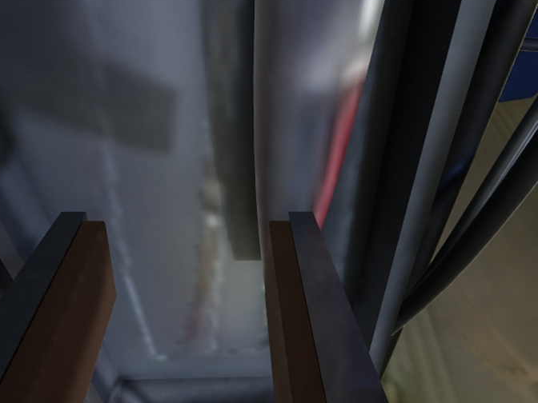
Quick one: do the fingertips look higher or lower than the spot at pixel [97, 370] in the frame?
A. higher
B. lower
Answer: A
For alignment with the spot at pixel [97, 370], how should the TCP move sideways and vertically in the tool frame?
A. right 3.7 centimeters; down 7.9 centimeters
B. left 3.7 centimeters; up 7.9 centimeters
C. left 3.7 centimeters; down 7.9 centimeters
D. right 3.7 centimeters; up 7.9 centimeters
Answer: C
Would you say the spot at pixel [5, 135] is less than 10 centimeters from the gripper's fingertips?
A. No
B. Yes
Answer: B
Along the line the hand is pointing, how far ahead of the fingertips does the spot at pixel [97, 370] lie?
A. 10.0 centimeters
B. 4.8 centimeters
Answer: B
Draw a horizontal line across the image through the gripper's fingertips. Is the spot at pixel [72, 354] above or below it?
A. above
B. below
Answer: B
